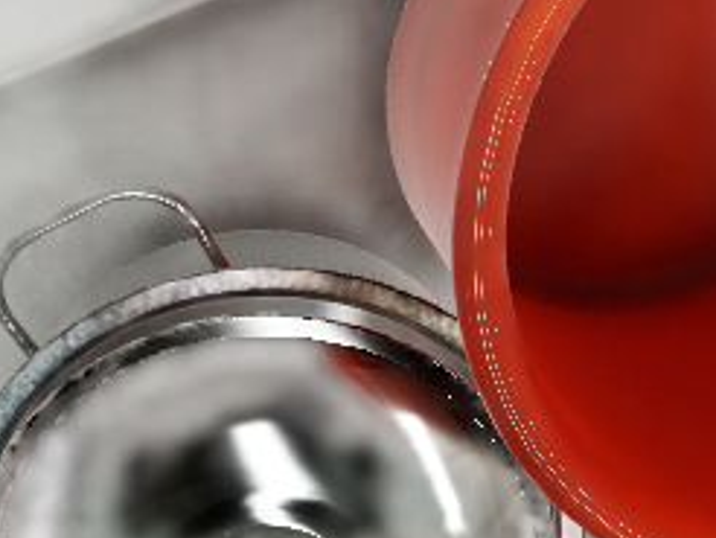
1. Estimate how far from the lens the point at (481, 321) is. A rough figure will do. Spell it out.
four inches
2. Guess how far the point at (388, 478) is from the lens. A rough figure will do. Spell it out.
six inches
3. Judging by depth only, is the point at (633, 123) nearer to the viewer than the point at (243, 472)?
no
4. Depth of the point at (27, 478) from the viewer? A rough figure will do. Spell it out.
six inches
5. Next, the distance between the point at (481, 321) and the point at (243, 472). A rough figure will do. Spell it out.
two inches
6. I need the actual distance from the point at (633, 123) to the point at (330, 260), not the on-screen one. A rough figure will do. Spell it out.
two inches
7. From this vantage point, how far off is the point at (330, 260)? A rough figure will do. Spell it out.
seven inches
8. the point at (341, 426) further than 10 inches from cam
no
